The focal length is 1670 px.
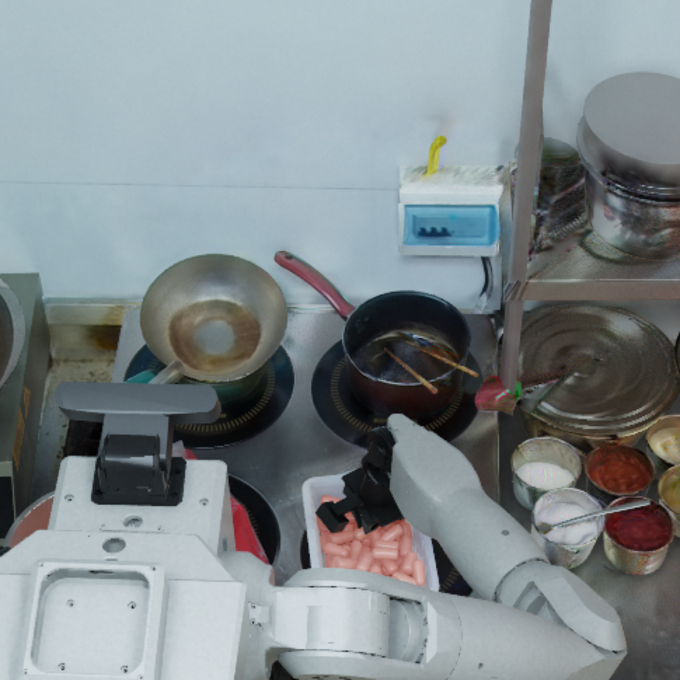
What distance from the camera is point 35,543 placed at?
1.67 m

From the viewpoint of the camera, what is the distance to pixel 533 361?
2.90 m

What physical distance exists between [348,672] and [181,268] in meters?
1.18

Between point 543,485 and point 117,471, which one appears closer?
point 117,471

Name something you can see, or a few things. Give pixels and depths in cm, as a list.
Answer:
- chilli cup (617, 481): 284.3 cm
- steel pot (635, 143): 245.2 cm
- metal wok (246, 320): 284.6 cm

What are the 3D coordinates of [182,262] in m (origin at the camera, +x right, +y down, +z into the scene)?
(-0.265, -0.130, 2.823)

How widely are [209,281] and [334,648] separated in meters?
1.18

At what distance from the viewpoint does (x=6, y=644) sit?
5.234 ft

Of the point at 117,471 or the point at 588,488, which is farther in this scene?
the point at 588,488

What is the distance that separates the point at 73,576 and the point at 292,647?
0.910 ft

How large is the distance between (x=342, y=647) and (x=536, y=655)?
0.29 metres

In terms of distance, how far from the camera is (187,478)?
1.82m

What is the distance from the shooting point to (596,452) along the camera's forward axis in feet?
9.36

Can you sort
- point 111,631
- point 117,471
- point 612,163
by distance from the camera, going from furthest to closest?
point 612,163 → point 117,471 → point 111,631

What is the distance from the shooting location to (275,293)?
2807mm

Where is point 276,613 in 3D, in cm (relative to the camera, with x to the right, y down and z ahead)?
(-6.7, 29.1, 178.1)

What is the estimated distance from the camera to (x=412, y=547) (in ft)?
8.53

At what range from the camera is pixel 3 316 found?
9.371ft
